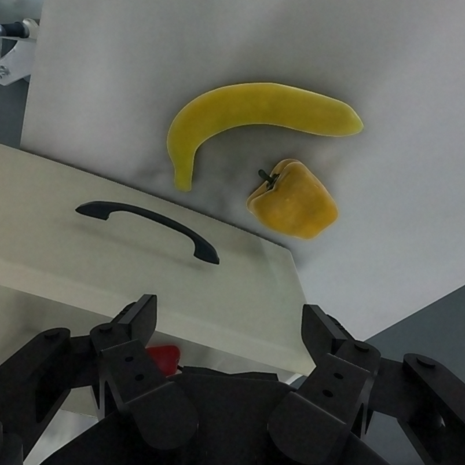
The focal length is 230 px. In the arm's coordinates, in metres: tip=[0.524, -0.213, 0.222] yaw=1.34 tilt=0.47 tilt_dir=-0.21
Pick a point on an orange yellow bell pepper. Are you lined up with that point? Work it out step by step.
Orange yellow bell pepper: at (289, 203)
Spot straight below the gripper: (229, 194)
Gap right in the picture ≈ 0.056 m
Gap up in the picture ≈ 0.020 m (measured in the arm's xy plane; from this camera angle, the point appears below the landing spot)
Picture right, in the arm's axes = (cos(yaw), sin(yaw)) = (cos(1.34), sin(1.34)) = (0.229, 0.973)
Picture up, in the arm's axes = (-sin(yaw), cos(yaw)) = (-0.973, 0.229)
Move = gap right · picture right + gap up · picture up = 0.056 · (0.229, 0.973) + 0.020 · (-0.973, 0.229) = (-0.007, 0.059) m
Target = tip + move = (0.524, -0.213) + (-0.007, 0.059) = (0.517, -0.154) m
Length of the move = √((-0.007)² + 0.059²) = 0.059 m
Lined up (within 0.02 m)? 0.059 ≥ 0.02, so no
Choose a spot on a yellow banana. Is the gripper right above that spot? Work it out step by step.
Yellow banana: at (294, 103)
Spot straight below the gripper: (229, 194)
Gap right in the picture ≈ 0.051 m
Gap up in the picture ≈ 0.102 m
Picture right, in the arm's axes = (cos(yaw), sin(yaw)) = (cos(1.34), sin(1.34)) = (0.229, 0.973)
Picture up, in the arm's axes = (-sin(yaw), cos(yaw)) = (-0.973, 0.229)
Move = gap right · picture right + gap up · picture up = 0.051 · (0.229, 0.973) + 0.102 · (-0.973, 0.229) = (-0.088, 0.073) m
Target = tip + move = (0.524, -0.213) + (-0.088, 0.073) = (0.436, -0.140) m
Length of the move = √((-0.088)² + 0.073²) = 0.114 m
Lined up (within 0.02 m)? 0.114 ≥ 0.02, so no
